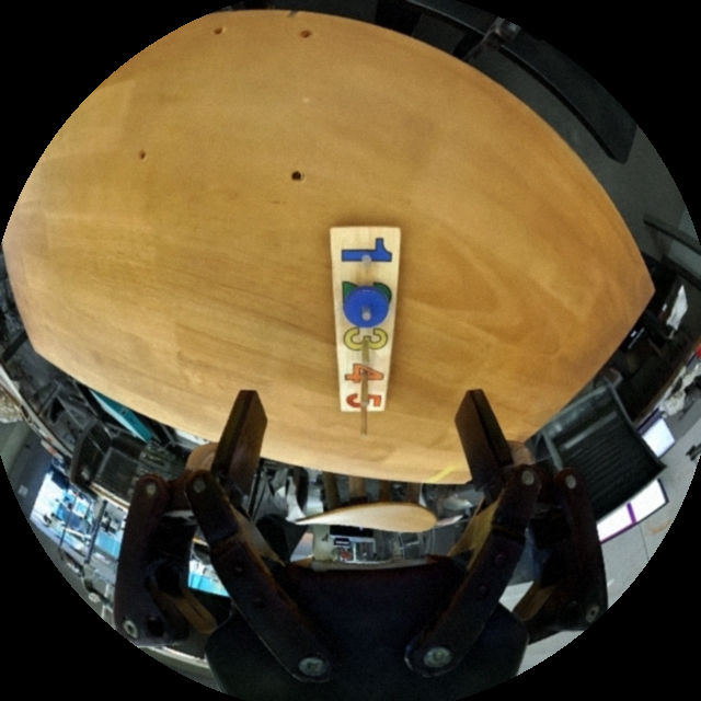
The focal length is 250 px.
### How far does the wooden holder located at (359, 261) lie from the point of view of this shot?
Approx. 7.5 inches.

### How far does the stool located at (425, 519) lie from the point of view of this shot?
Approx. 23.5 inches.

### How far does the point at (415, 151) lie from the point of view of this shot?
Approx. 5.6 inches.

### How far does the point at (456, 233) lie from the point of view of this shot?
Approx. 7.2 inches.

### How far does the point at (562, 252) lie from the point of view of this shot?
Approx. 7.0 inches.

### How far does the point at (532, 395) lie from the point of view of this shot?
Approx. 12.4 inches.

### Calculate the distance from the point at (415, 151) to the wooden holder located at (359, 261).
Approx. 3.9 inches.

